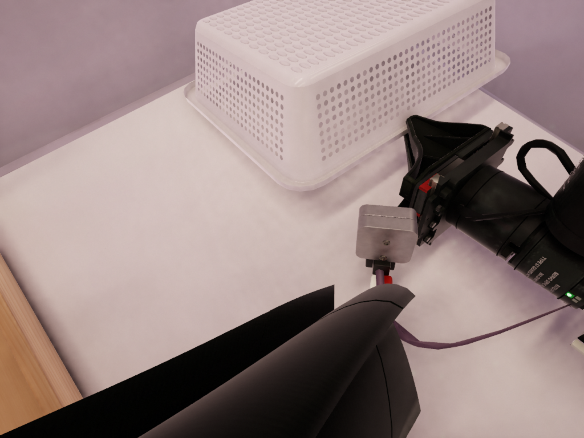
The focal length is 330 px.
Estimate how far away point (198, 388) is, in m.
0.07
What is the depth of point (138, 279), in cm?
34.5
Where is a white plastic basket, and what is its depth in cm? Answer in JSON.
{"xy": [284, 41], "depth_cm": 30.6}
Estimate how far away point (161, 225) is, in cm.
37.4
